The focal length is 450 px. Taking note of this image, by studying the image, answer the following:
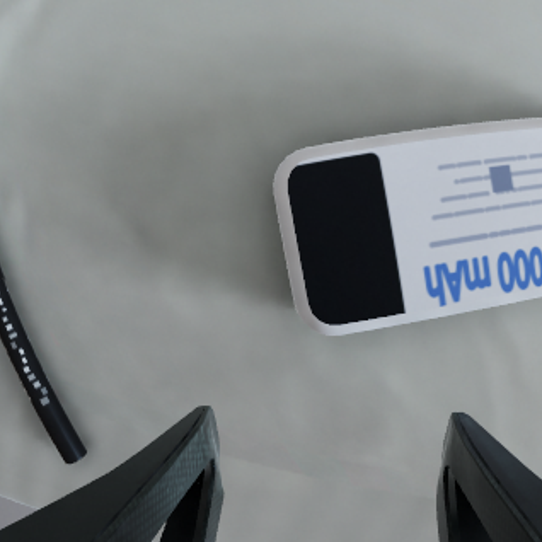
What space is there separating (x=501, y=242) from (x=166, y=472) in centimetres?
12.9

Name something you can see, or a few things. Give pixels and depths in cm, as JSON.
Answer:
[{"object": "white rounded block", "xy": [360, 271], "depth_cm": 14.9}]

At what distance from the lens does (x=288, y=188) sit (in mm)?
150

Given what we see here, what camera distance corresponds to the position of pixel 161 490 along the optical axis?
66mm

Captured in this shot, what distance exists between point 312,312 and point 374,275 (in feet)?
0.080

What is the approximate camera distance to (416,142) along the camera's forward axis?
0.467 ft

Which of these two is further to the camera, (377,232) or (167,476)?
(377,232)

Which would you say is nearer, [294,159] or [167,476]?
[167,476]

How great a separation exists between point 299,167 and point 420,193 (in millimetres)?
41

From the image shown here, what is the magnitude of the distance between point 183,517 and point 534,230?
0.140 m

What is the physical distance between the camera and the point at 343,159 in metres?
0.146

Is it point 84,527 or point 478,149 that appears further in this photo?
point 478,149

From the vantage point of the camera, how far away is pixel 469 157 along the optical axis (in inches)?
5.52

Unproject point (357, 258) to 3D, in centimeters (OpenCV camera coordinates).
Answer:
(2.9, -0.4, 14.9)

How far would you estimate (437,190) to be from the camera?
0.469ft

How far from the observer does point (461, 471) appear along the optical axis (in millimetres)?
75

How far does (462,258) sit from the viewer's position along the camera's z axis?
14.4cm

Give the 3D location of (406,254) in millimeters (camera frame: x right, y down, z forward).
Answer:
(45, -6, 147)
